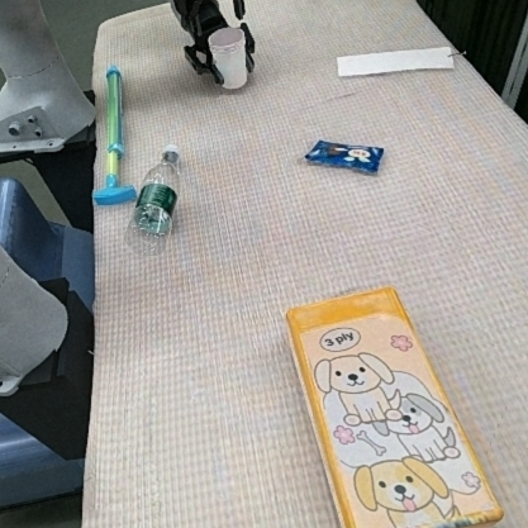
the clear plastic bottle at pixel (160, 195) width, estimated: 6 centimeters.
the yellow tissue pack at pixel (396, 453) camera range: 47 centimeters.
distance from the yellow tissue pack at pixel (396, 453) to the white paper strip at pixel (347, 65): 77 centimeters.
